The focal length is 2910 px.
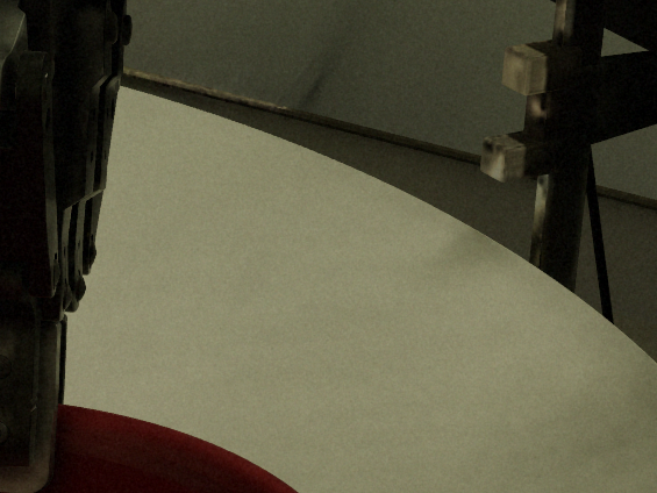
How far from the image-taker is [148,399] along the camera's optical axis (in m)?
0.907

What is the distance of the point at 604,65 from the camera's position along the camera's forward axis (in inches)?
41.22

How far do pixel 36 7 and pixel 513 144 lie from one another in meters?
0.467

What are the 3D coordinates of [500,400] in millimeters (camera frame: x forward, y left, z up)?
(922, -54, -49)

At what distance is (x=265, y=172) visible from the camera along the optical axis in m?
1.088

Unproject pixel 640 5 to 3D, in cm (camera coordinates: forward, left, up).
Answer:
(102.5, -11.0, 8.5)

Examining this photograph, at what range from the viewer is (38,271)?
59.4cm

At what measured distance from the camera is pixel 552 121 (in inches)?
40.94

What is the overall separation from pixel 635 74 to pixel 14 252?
501 millimetres

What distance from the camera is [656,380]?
0.942 m

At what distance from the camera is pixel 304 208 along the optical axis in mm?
1058

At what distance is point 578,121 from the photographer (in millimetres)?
1047

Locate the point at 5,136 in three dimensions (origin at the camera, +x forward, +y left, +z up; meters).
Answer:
(0.577, 0.064, 0.022)

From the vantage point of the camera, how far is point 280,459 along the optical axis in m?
0.875

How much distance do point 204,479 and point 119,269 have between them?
0.388 meters
